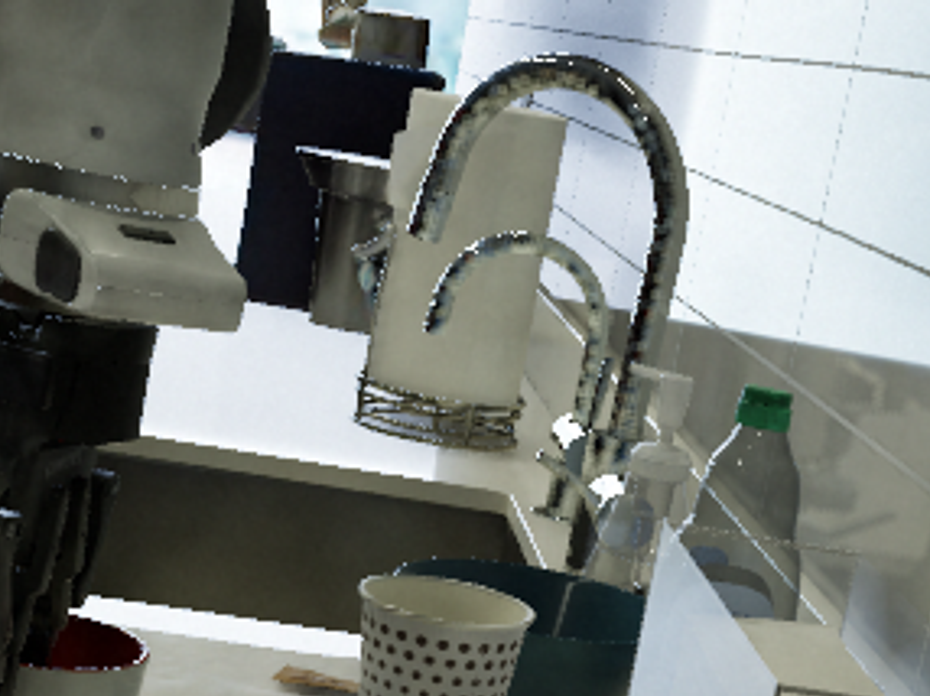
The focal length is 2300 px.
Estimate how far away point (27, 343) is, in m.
0.861
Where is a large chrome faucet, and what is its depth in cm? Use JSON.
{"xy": [424, 229], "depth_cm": 181.9}
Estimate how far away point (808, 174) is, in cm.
157.2
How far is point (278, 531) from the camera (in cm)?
202.8
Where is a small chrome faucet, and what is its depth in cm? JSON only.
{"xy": [450, 284], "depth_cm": 190.4}
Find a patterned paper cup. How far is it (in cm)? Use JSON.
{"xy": [434, 626], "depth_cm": 110.4}
